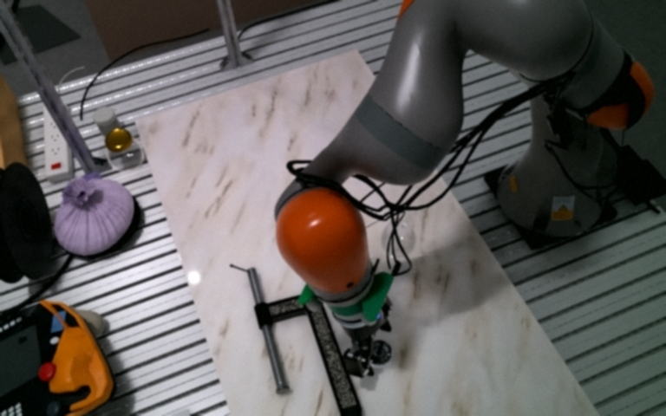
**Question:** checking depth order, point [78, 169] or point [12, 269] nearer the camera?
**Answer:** point [12, 269]

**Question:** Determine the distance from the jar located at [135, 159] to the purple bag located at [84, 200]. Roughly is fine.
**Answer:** approx. 0.2 m

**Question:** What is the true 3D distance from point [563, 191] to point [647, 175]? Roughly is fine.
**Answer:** approx. 0.3 m

